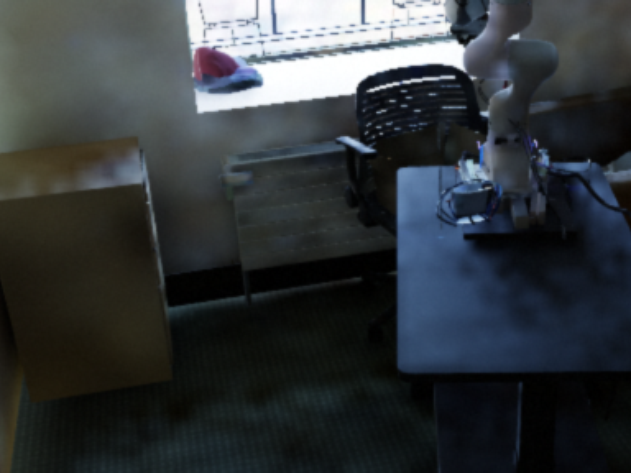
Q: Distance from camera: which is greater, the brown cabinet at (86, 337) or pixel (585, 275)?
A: Between the brown cabinet at (86, 337) and pixel (585, 275), the object deeper in the scene is the brown cabinet at (86, 337).
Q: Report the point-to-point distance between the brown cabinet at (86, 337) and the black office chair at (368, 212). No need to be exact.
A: The estimated distance from the black office chair at (368, 212) to the brown cabinet at (86, 337) is 105 cm.
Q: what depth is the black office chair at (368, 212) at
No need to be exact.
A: Relative to the camera, the black office chair at (368, 212) sits at a depth of 339 cm.
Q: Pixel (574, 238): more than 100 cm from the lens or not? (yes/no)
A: Yes
